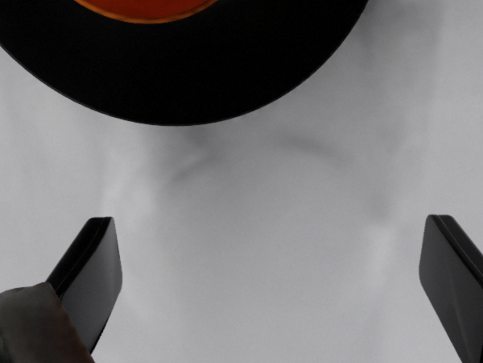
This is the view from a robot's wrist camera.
[request] How should I move — left/right, up/down — so the gripper aims at pixel column 127, row 102? In mm, please.
[reply] 63 mm left, 14 mm up
[request] How much further along its pointing direction must the tool tip go to reach the level of pixel column 127, row 102? In mm, please.
[reply] Approx. 82 mm
